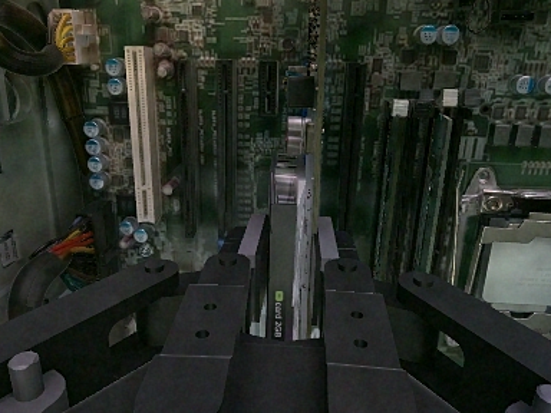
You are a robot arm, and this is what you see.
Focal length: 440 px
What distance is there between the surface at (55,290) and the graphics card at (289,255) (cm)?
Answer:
13.9
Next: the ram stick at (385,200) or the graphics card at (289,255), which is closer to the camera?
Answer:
graphics card
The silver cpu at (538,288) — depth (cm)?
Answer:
22.8
